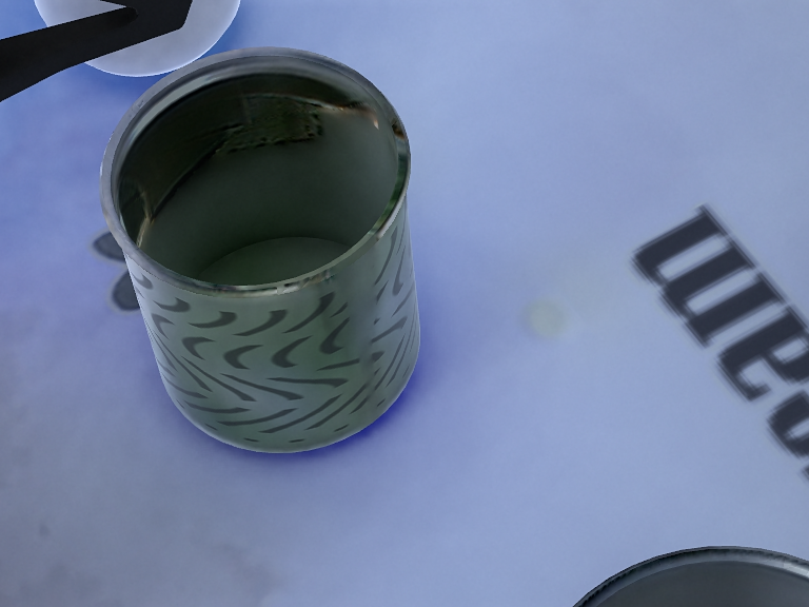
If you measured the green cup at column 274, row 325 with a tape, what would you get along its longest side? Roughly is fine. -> 10 cm.
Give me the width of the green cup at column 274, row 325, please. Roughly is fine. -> 7 cm.
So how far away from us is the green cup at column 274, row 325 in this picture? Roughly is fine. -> 63 cm.
